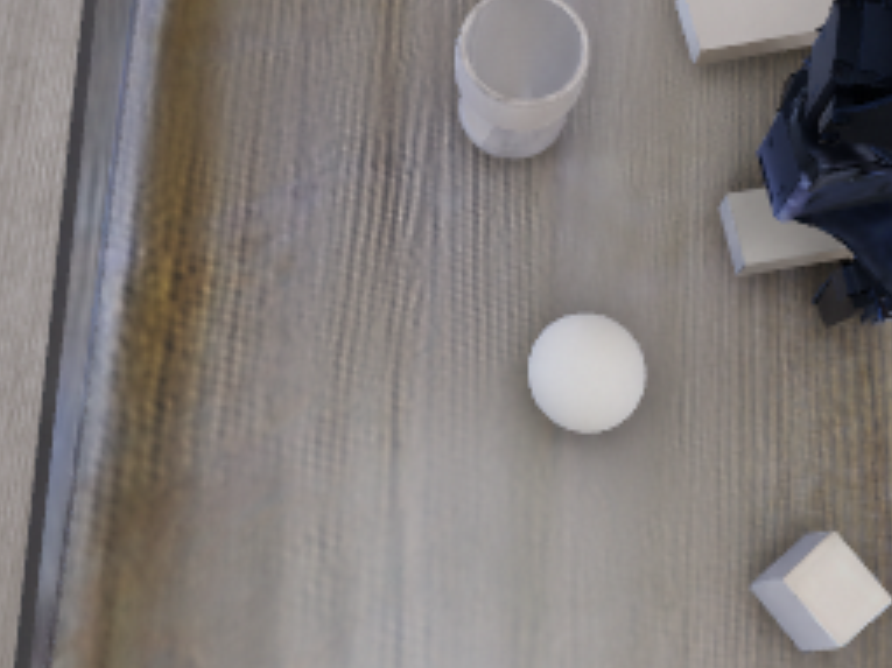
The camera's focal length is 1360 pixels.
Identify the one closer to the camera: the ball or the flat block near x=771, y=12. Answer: the ball
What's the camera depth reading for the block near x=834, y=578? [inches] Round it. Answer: approx. 18 inches
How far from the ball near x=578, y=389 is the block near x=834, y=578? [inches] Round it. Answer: approx. 4 inches
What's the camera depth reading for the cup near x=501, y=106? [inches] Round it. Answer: approx. 19 inches
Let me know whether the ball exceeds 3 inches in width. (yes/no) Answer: no
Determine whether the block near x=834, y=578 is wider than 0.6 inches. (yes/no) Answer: yes
